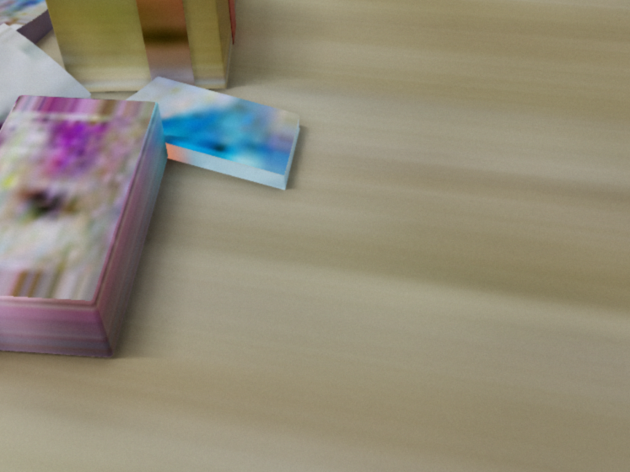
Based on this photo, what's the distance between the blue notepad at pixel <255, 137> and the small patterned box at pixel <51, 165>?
165 mm
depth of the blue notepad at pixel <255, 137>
603 mm
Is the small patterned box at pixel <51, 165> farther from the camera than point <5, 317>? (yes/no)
Yes
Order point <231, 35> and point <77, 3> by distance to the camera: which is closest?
Point <77, 3>
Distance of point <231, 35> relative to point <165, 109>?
136 mm
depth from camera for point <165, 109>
631 mm
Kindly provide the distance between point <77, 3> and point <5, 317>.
296 mm
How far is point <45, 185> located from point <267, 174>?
165 mm
